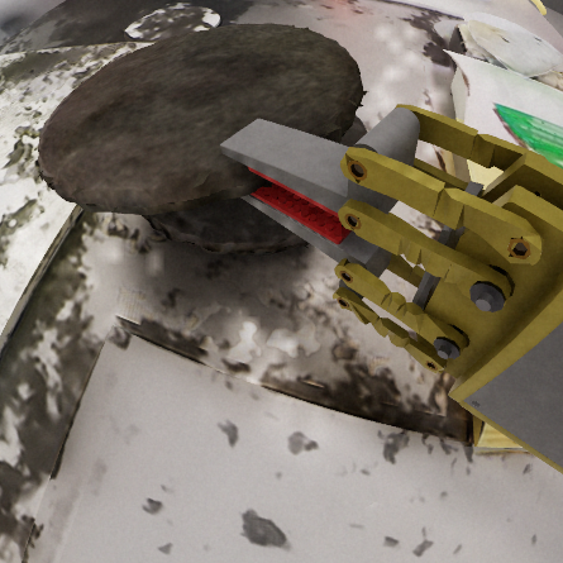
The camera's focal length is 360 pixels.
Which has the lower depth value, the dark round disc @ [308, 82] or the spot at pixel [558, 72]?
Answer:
dark round disc @ [308, 82]
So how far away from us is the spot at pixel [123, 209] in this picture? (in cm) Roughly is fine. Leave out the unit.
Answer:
14
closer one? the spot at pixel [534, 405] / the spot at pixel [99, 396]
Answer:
spot at pixel [534, 405]
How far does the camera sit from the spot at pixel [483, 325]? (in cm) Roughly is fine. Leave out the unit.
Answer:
10
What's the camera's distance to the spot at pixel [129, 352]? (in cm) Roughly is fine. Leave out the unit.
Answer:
20
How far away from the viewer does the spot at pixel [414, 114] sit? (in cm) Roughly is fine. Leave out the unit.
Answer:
9
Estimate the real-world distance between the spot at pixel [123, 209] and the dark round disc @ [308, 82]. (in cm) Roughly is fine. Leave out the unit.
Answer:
11
